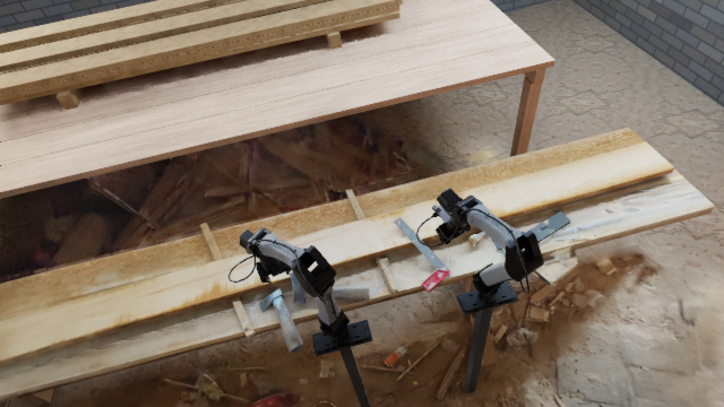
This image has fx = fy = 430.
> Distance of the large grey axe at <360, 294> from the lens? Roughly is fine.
1.7 m
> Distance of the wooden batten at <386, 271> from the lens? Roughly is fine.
1.7 m
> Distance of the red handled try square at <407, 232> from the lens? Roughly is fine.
1.8 m
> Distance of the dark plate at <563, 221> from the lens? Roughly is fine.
1.8 m
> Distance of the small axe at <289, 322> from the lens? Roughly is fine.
1.6 m
